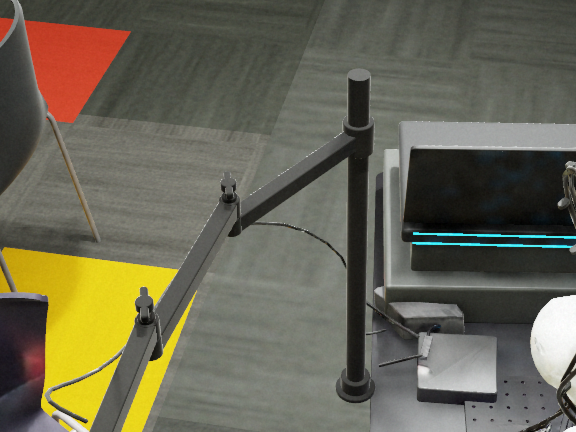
What is the depth value of the spot at (403, 201)?
A) 13.1 ft
B) 2.8 ft
C) 6.1 ft
C) 6.1 ft
What is the depth value of the spot at (363, 285)?
A) 0.5 ft
B) 1.2 ft
C) 5.3 ft
D) 2.5 ft
C) 5.3 ft
What's the camera's distance to the spot at (546, 342)?
A) 4.1 ft
B) 5.9 ft
A) 4.1 ft
The spot at (454, 321) and the spot at (363, 285): distance?
A) 0.3 ft
B) 0.5 ft
C) 0.9 ft
C) 0.9 ft
